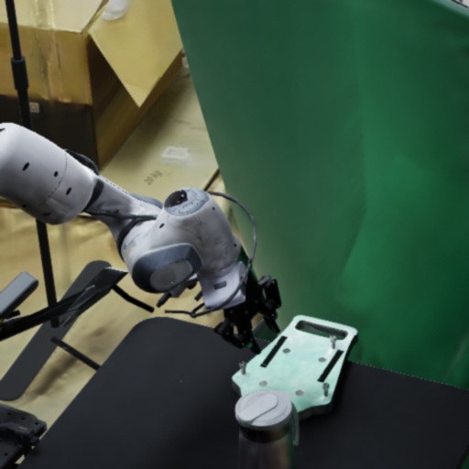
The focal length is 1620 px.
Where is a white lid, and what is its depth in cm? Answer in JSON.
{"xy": [268, 401], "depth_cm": 248.7}
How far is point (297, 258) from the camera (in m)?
3.21
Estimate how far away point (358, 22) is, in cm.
266.5
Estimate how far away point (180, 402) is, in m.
2.87
